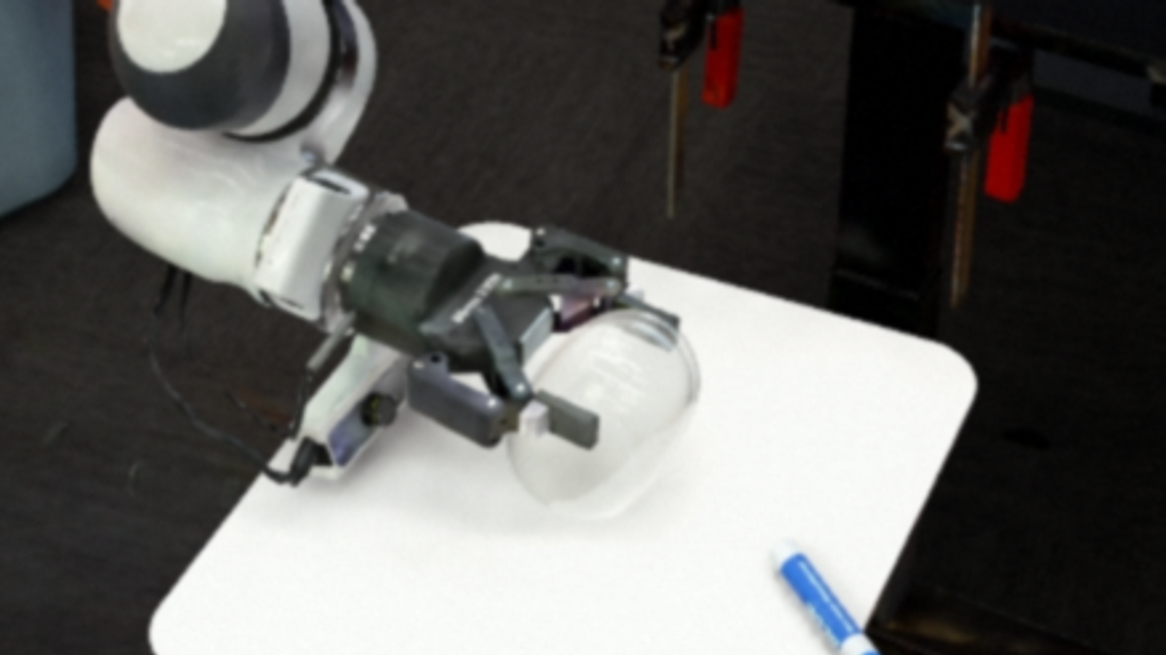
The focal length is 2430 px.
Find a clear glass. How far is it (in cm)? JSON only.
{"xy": [634, 411], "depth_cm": 126.7}
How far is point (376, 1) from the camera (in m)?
2.90
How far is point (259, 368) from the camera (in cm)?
242.8
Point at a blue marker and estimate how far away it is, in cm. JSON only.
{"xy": [821, 613], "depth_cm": 128.4}
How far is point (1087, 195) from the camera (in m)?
2.57
